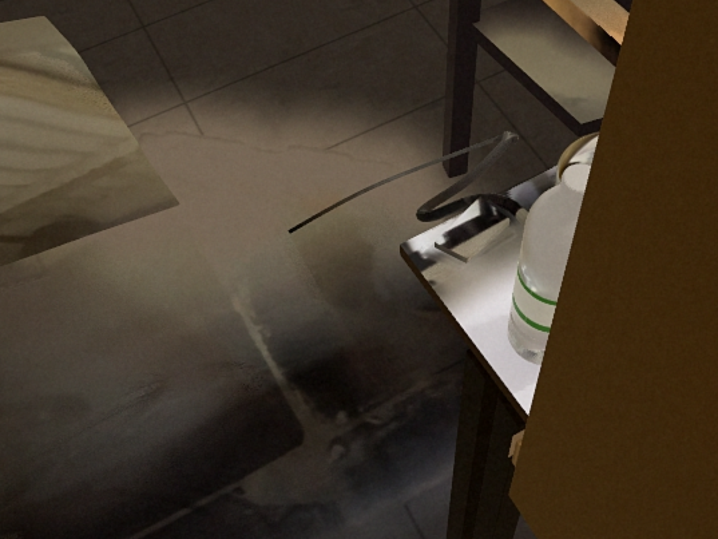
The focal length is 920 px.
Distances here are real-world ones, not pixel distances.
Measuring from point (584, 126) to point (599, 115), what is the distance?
0.091 ft

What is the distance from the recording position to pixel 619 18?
3.927 ft

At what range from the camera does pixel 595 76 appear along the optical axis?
148.8 cm

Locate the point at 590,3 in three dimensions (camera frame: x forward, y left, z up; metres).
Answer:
(1.219, -0.302, 0.347)

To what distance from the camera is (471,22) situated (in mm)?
1568

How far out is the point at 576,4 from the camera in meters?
1.221

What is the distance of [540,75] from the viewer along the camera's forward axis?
149.5 cm

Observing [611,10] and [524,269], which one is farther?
[611,10]

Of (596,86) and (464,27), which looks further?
(464,27)

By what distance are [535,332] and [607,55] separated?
55.3cm

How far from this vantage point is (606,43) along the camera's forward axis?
3.912ft

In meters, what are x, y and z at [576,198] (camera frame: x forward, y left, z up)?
(0.664, -0.155, 0.051)

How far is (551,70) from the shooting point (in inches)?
59.09

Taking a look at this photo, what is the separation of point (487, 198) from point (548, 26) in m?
0.721

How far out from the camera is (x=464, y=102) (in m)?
1.724

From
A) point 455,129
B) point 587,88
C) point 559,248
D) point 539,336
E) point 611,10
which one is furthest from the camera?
point 455,129

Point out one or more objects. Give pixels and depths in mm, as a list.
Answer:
- black hose [452,207]: 984 mm

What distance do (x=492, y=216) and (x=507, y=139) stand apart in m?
0.311
